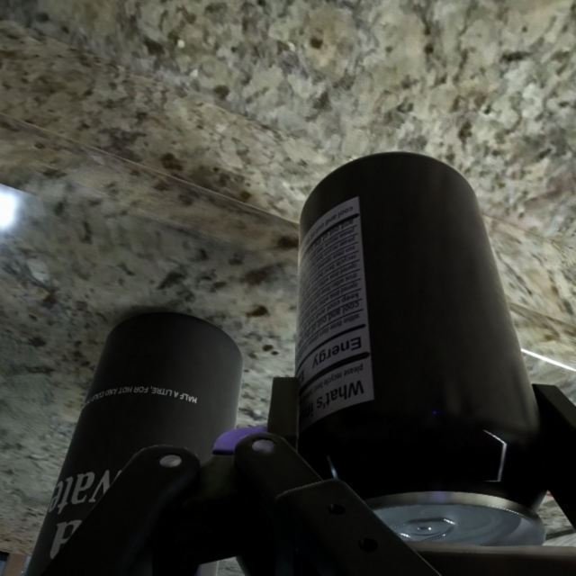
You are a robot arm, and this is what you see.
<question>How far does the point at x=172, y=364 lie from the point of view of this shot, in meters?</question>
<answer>Approx. 0.248 m.</answer>
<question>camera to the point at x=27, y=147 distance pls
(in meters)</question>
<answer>Approx. 0.227 m.</answer>
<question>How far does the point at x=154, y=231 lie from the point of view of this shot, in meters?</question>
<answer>Approx. 0.235 m.</answer>
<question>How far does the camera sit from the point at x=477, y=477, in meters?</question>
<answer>Approx. 0.121 m.</answer>
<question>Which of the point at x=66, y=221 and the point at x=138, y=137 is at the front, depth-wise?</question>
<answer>The point at x=66, y=221.</answer>
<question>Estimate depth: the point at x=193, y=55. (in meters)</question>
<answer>Approx. 0.299 m.</answer>
